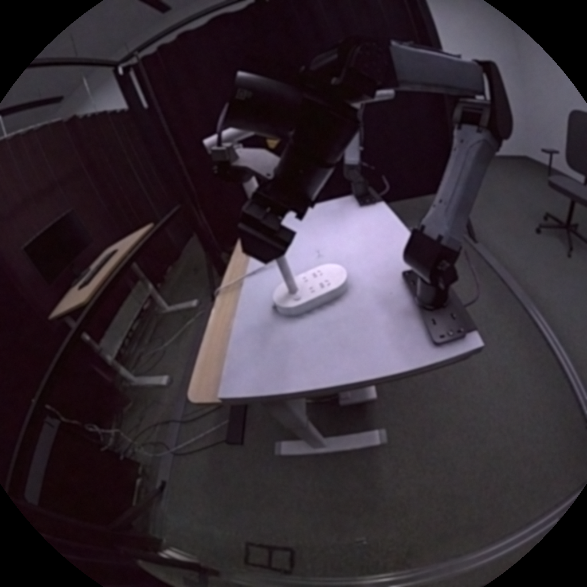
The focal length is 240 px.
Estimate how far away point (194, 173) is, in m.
1.496
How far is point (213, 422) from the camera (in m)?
1.038
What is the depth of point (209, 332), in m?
0.592
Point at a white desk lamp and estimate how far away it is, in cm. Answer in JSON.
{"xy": [324, 290], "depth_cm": 50.6}
